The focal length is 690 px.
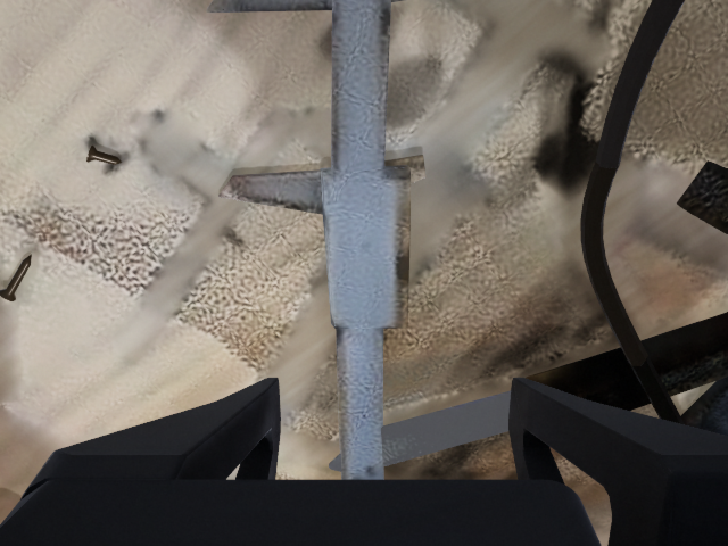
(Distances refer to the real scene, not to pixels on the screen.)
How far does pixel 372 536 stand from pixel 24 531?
40mm

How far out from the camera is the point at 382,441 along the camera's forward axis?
0.279 meters

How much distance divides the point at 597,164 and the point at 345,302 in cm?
10.1

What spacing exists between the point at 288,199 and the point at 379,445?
0.350ft

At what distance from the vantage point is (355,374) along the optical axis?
0.881 feet

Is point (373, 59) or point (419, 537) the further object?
point (373, 59)

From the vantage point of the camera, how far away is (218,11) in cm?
22.3

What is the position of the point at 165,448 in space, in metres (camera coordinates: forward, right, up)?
(0.094, -0.027, -0.024)

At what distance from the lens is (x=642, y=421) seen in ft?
0.366

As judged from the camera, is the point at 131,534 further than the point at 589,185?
No

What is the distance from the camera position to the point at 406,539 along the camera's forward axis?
78 mm

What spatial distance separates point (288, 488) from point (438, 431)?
200 millimetres

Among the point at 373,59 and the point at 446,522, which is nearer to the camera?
the point at 446,522

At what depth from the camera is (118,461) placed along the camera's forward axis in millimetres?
89

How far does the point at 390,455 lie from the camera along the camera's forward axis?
28.1 centimetres

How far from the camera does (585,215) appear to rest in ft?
0.747

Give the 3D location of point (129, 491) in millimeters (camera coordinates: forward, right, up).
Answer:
(84, -29, -27)
